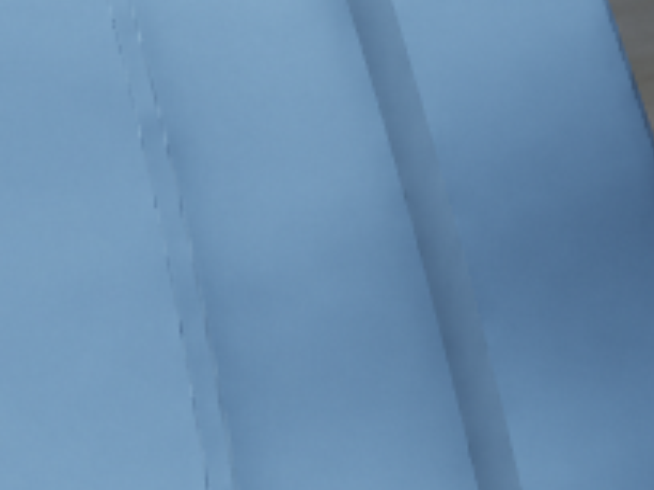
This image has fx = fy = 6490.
The distance between the lens and the spot at (379, 132) is 0.476 metres.
The distance of the spot at (56, 225) from the spot at (453, 110) is about 0.032 metres.
Measured from the camera, the spot at (408, 155) is 0.469 metres away.
The depth of the spot at (56, 225) is 0.456 metres.
